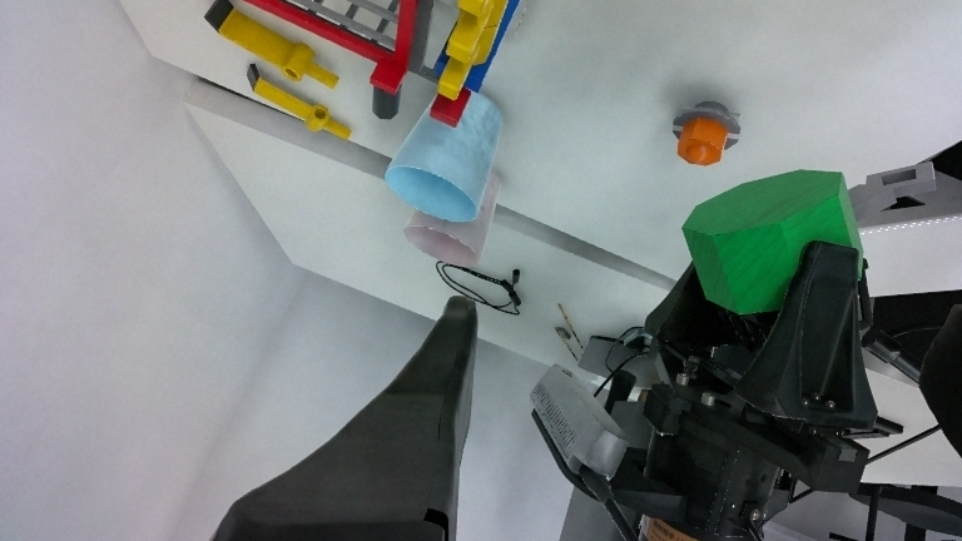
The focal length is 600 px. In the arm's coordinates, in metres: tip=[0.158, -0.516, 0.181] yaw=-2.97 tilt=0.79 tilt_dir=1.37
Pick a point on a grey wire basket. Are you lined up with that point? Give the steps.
Grey wire basket: pixel (387, 65)
Spot straight below the gripper: above the picture
Error right in the picture ≈ -0.163 m
Error up in the picture ≈ -0.161 m
Picture right, in the arm's axes = (cos(yaw), sin(yaw)) = (cos(-2.97), sin(-2.97)) = (-0.985, -0.171)
Picture up, in the arm's axes = (-sin(yaw), cos(yaw)) = (0.171, -0.985)
Move = error right × picture right + error up × picture up = -0.163 × (-0.985, -0.171) + (-0.161) × (0.171, -0.985) = (0.133, 0.186) m
Target = tip + move = (0.158, -0.516) + (0.133, 0.186) = (0.291, -0.330) m
Distance to move = √(0.133² + 0.186²) = 0.229 m
Lined up (within 0.02 m)? 0.229 ≥ 0.02, so no
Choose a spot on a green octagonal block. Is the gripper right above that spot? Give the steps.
Green octagonal block: pixel (765, 248)
Spot straight below the gripper: above the picture
Error right in the picture ≈ 0.045 m
Error up in the picture ≈ -0.114 m
Picture right, in the arm's axes = (cos(yaw), sin(yaw)) = (cos(-2.97), sin(-2.97)) = (-0.985, -0.171)
Picture up, in the arm's axes = (-sin(yaw), cos(yaw)) = (0.171, -0.985)
Move = error right × picture right + error up × picture up = 0.045 × (-0.985, -0.171) + (-0.114) × (0.171, -0.985) = (-0.064, 0.105) m
Target = tip + move = (0.158, -0.516) + (-0.064, 0.105) = (0.094, -0.411) m
Distance to move = √((-0.064)² + 0.105²) = 0.123 m
Lined up (within 0.02 m)? 0.123 ≥ 0.02, so no
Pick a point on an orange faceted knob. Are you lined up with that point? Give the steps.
Orange faceted knob: pixel (715, 134)
Spot straight below the gripper: above the picture
Error right in the picture ≈ 0.028 m
Error up in the picture ≈ -0.193 m
Picture right, in the arm's axes = (cos(yaw), sin(yaw)) = (cos(-2.97), sin(-2.97)) = (-0.985, -0.171)
Picture up, in the arm's axes = (-sin(yaw), cos(yaw)) = (0.171, -0.985)
Move = error right × picture right + error up × picture up = 0.028 × (-0.985, -0.171) + (-0.193) × (0.171, -0.985) = (-0.061, 0.185) m
Target = tip + move = (0.158, -0.516) + (-0.061, 0.185) = (0.097, -0.331) m
Distance to move = √((-0.061)² + 0.185²) = 0.195 m
Lined up (within 0.02 m)? 0.195 ≥ 0.02, so no
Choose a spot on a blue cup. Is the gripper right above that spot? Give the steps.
Blue cup: pixel (439, 162)
Spot straight below the gripper: above the picture
Error right in the picture ≈ -0.137 m
Error up in the picture ≈ -0.246 m
Picture right, in the arm's axes = (cos(yaw), sin(yaw)) = (cos(-2.97), sin(-2.97)) = (-0.985, -0.171)
Picture up, in the arm's axes = (-sin(yaw), cos(yaw)) = (0.171, -0.985)
Move = error right × picture right + error up × picture up = -0.137 × (-0.985, -0.171) + (-0.246) × (0.171, -0.985) = (0.093, 0.266) m
Target = tip + move = (0.158, -0.516) + (0.093, 0.266) = (0.251, -0.250) m
Distance to move = √(0.093² + 0.266²) = 0.282 m
Lined up (within 0.02 m)? 0.282 ≥ 0.02, so no
